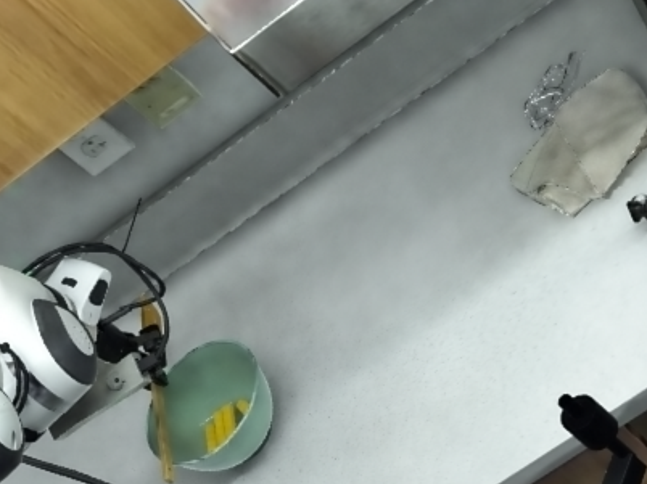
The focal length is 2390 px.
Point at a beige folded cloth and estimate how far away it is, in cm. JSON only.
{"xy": [607, 106], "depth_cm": 271.5}
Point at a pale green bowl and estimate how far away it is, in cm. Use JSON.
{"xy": [224, 362], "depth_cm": 285.6}
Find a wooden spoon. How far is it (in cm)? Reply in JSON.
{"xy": [163, 439], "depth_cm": 273.6}
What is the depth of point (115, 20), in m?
2.40
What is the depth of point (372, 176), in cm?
294.5
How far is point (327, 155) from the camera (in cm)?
301.2
